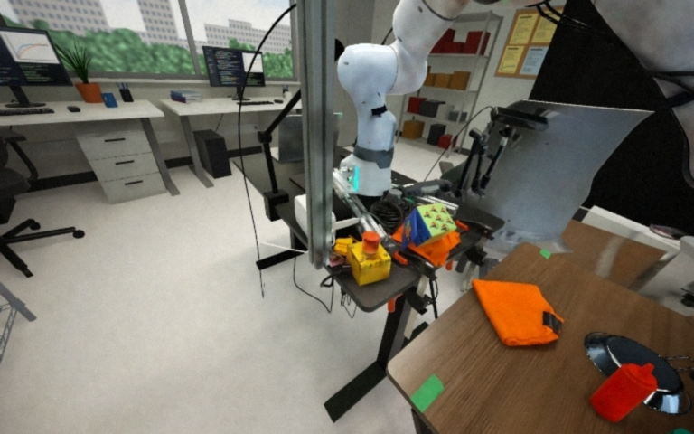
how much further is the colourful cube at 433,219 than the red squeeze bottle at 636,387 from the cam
approx. 23.1 cm
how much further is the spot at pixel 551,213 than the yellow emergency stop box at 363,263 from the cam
approx. 53.2 cm
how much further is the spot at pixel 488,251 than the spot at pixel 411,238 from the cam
approx. 57.9 cm
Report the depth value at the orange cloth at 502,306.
approx. 50.2 cm
